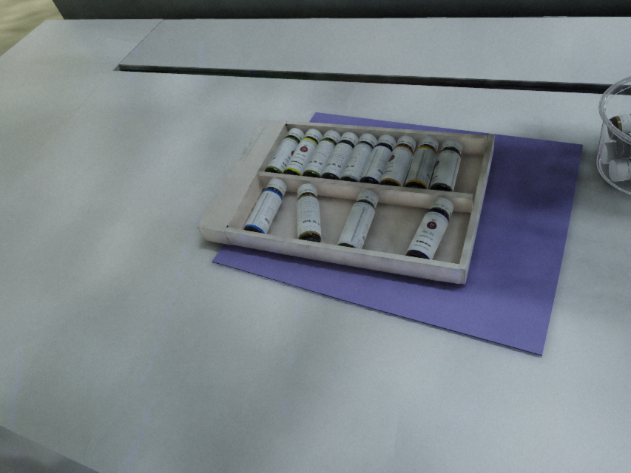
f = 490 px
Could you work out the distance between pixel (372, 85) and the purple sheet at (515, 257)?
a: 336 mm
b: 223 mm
a
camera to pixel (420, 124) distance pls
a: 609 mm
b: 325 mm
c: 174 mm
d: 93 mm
a
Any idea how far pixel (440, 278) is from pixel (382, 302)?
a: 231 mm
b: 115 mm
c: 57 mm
c
